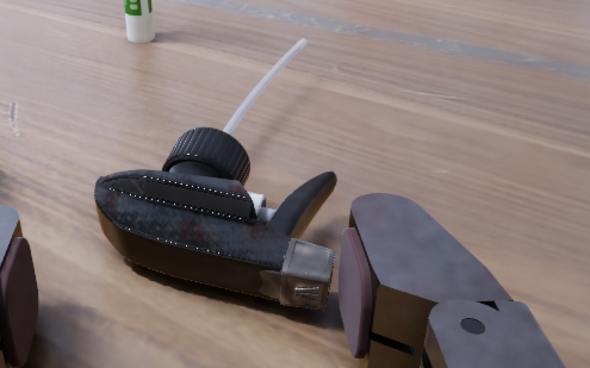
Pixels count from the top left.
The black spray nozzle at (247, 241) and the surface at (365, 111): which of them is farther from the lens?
surface at (365, 111)

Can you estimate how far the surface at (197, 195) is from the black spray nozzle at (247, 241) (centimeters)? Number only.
2.5

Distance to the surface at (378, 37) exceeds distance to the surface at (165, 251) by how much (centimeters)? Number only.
19.9

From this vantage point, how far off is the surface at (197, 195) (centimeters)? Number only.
19.5

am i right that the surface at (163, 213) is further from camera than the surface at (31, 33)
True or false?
False.

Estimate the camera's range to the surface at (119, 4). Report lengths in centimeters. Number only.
42.1

